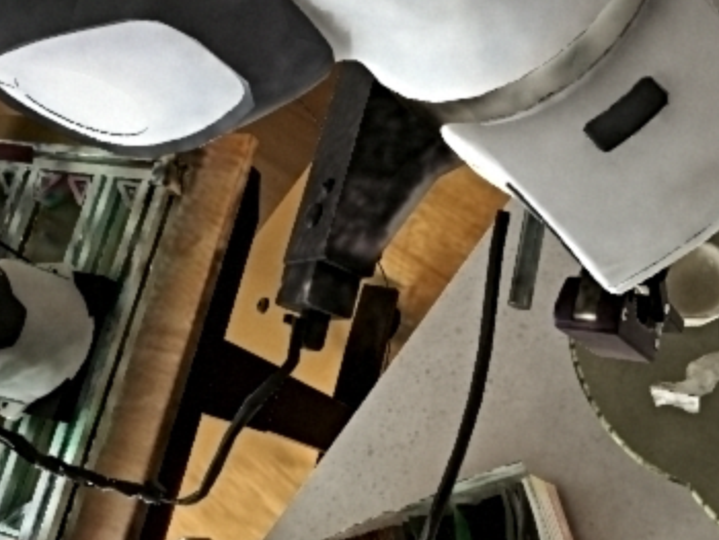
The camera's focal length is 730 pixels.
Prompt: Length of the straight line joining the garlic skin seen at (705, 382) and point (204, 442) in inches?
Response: 56.3 in

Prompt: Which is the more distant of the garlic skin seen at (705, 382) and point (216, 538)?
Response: point (216, 538)

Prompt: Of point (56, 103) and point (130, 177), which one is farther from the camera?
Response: point (130, 177)

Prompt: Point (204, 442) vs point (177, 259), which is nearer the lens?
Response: point (177, 259)

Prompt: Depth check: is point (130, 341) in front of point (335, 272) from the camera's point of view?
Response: no

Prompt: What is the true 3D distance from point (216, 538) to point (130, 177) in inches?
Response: 37.1 in

